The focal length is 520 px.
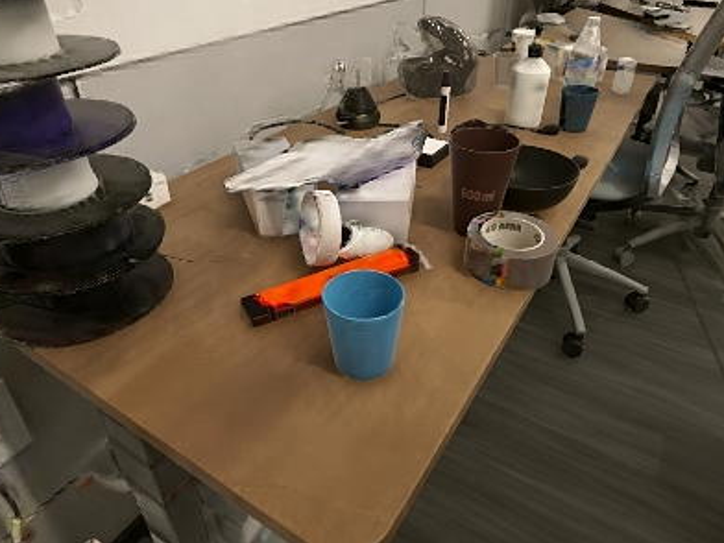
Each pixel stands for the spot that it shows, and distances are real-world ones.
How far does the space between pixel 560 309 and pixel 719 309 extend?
0.521m

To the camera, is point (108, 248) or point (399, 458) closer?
point (399, 458)

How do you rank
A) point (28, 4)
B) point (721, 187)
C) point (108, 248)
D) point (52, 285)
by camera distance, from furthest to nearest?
point (721, 187), point (108, 248), point (52, 285), point (28, 4)

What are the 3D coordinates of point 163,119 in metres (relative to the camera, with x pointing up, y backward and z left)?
(0.259, -0.861, 0.336)

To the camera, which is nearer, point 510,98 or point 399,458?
point 399,458

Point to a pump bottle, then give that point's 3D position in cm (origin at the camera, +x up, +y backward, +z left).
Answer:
[525, 109], at (33.2, -104.9, -33.5)

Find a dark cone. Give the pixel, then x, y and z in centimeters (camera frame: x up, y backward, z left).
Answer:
[353, 113], at (32.6, -105.0, 1.7)

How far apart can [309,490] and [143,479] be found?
1.293 ft

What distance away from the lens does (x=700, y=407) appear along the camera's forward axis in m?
1.395

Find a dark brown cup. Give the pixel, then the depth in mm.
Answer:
(475,174), 648 mm

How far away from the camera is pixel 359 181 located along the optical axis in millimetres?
701

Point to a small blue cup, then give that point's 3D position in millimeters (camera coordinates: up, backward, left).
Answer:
(368,342), at (-63, -467, -6)

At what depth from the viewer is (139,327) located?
569 millimetres

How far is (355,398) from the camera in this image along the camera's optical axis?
48.9 centimetres

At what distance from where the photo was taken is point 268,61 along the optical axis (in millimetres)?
1024

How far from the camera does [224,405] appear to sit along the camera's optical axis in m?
0.482

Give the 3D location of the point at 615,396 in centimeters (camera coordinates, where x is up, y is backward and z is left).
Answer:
(-33.5, -142.5, -68.8)

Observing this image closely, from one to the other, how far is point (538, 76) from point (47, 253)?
90.6cm

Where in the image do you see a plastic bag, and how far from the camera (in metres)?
[301,161], 0.713 metres

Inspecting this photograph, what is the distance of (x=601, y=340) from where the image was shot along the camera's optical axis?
1.603m

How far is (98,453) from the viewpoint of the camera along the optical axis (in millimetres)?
982

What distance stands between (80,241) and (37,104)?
0.136 meters
